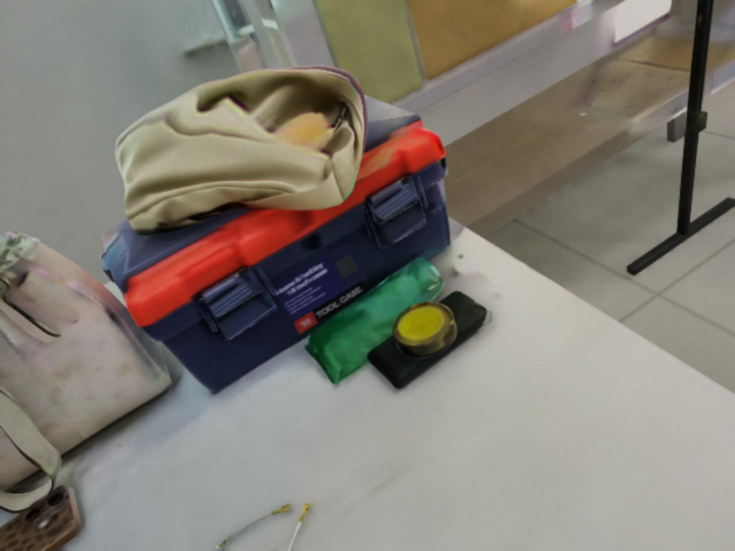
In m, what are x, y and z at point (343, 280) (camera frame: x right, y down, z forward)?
(-0.029, 0.006, 0.691)

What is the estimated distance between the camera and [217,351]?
0.64m

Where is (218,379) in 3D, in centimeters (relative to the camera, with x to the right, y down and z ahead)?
(-17.8, 12.4, 66.5)

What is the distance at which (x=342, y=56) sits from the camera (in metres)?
0.99

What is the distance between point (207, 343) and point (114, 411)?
6.18 inches

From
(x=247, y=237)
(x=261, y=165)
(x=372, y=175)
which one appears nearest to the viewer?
(x=261, y=165)

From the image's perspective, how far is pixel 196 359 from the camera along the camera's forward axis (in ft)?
2.08

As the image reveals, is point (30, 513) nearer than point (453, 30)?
Yes

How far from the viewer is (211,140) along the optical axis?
558mm

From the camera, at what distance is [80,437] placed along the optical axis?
0.66 meters

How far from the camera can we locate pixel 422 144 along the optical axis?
25.48 inches

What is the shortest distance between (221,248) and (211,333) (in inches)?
3.98

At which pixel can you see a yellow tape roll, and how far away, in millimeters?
(422,332), 606 millimeters

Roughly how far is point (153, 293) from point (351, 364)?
0.749 ft

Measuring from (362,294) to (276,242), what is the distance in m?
0.15

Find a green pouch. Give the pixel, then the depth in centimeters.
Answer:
[373, 316], 67.0 centimeters

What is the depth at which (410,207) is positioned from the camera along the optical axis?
674 mm

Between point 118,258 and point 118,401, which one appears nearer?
point 118,258

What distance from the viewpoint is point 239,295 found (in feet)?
2.00
